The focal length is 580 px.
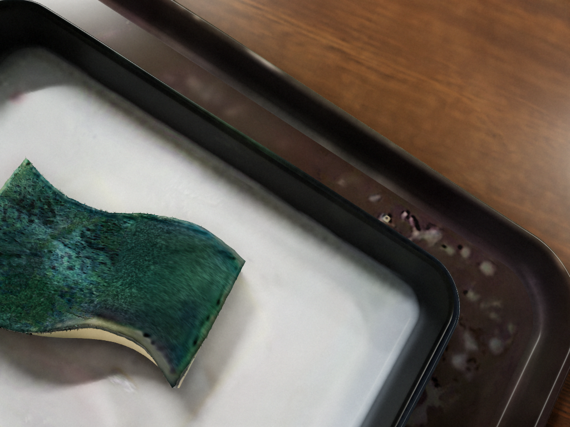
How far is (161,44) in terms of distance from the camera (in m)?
0.330

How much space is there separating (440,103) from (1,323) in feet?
0.855

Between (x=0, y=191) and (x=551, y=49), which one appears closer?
(x=0, y=191)

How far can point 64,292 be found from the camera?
0.815ft

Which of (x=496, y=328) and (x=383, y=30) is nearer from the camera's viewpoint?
(x=496, y=328)

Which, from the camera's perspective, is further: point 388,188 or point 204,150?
point 388,188

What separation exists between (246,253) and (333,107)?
9.5cm

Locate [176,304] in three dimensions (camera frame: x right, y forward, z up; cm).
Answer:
(-4.8, 25.5, -4.0)

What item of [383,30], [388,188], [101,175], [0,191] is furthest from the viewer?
[383,30]

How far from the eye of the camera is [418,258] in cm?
26.9

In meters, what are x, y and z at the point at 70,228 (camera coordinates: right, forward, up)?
(-0.095, 0.257, -0.007)

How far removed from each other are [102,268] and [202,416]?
0.266 feet

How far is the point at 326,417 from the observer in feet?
0.888

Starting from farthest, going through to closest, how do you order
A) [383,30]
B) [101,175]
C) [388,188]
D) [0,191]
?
1. [383,30]
2. [388,188]
3. [101,175]
4. [0,191]

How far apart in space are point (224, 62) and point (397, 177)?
0.382ft

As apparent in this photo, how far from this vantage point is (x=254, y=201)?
0.297 meters

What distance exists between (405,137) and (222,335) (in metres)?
0.155

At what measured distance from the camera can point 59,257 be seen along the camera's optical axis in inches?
9.93

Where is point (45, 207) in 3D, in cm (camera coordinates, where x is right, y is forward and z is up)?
(-10.7, 25.8, 0.3)

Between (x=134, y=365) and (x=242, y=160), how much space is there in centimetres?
10.9

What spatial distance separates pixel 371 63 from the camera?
0.348 m

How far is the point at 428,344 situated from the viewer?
26.1cm

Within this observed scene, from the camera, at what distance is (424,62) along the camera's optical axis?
0.354 meters
